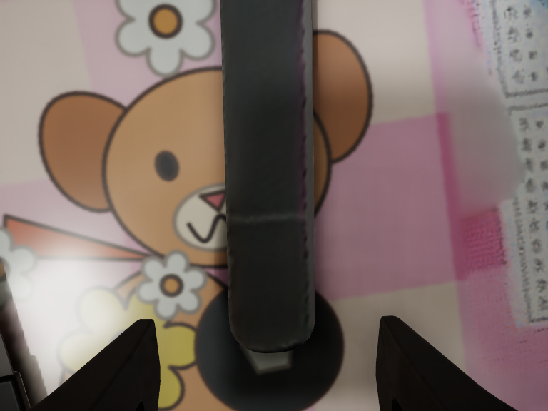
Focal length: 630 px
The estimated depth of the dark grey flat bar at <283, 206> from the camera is 13.9cm.
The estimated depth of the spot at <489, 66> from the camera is 13.8cm.
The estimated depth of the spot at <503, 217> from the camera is 14.4cm.
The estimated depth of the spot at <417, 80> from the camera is 13.9cm.
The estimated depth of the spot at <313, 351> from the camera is 14.9cm.
